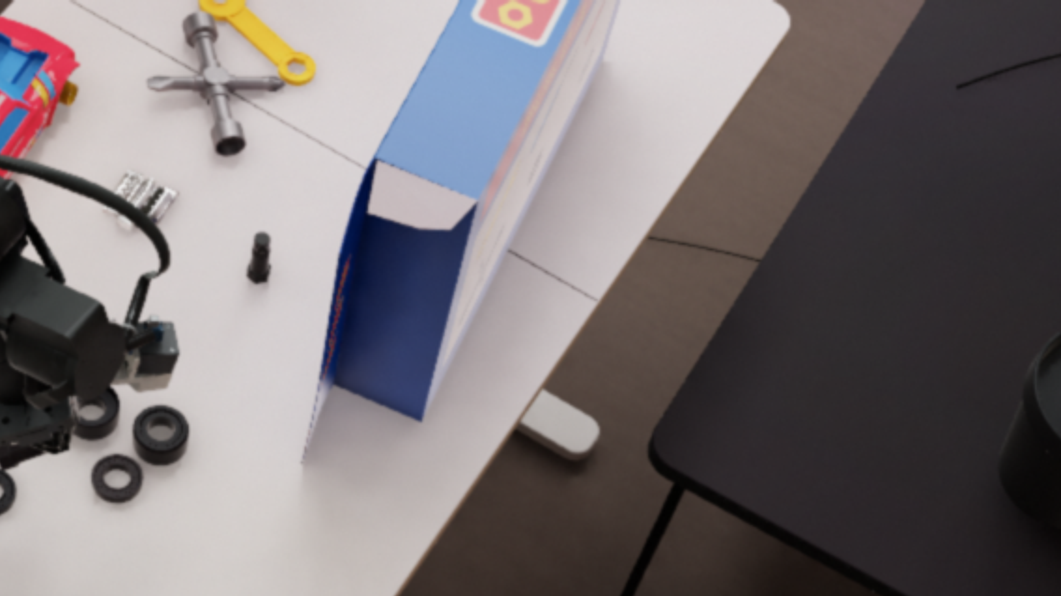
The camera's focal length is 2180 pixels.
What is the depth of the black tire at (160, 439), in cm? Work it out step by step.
True size ≈ 4.9 cm
Opposite edges: (160, 405), (160, 465)
Size in pixels = 465 - 405 = 60 px
Depth = focal length × true size / size in pixels = 2180 × 4.9 / 60 = 178.0 cm
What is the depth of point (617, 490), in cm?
267.8
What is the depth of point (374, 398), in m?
1.811
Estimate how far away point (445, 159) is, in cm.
155.8
